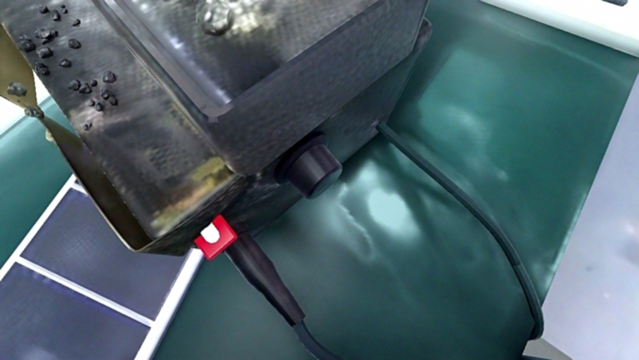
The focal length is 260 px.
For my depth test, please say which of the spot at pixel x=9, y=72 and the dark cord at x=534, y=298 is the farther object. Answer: The dark cord at x=534, y=298
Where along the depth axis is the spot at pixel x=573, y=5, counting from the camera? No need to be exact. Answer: 19 cm
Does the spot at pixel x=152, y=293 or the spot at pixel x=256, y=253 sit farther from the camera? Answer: The spot at pixel x=152, y=293
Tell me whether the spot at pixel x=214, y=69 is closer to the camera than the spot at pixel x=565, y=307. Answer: Yes
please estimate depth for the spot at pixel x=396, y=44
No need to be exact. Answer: 8 cm
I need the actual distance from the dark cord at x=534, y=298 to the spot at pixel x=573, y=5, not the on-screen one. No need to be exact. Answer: 21 cm
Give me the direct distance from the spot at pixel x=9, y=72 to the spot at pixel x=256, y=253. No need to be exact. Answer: 11 cm
